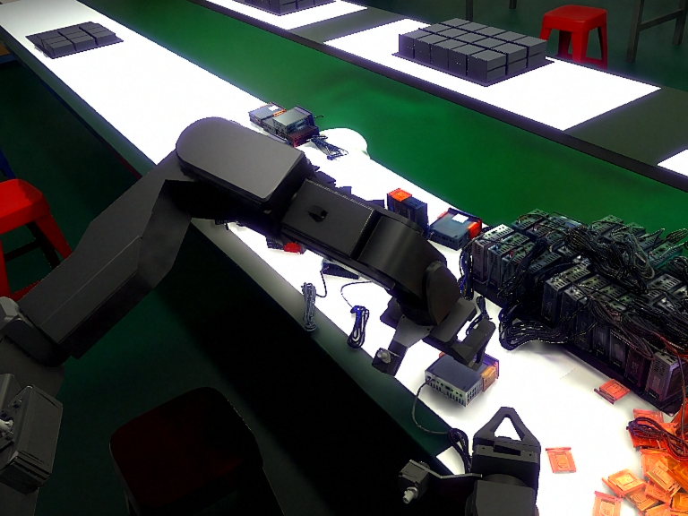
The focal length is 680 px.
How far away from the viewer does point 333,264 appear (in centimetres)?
121.9

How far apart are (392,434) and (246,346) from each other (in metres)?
0.61

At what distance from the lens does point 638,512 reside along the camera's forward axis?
0.79 metres

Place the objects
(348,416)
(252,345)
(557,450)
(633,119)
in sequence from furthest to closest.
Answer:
1. (252,345)
2. (348,416)
3. (633,119)
4. (557,450)

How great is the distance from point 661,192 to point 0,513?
1285 millimetres

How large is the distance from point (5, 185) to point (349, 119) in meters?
1.30

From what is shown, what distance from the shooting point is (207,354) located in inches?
87.04

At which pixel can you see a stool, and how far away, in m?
(208, 443), 1.319 m

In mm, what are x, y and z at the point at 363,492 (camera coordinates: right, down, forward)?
(49, 595, 1720)

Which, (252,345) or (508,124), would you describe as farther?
(252,345)

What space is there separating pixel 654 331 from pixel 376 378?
1.274 ft

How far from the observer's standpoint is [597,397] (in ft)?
3.09

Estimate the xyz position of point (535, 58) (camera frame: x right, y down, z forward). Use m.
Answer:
(0.574, -0.598, 2.032)

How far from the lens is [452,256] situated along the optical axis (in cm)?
125.3

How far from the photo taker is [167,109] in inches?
79.28

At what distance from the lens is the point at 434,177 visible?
4.987 feet

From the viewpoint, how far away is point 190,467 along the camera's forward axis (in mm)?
1275

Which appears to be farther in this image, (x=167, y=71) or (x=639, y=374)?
(x=167, y=71)
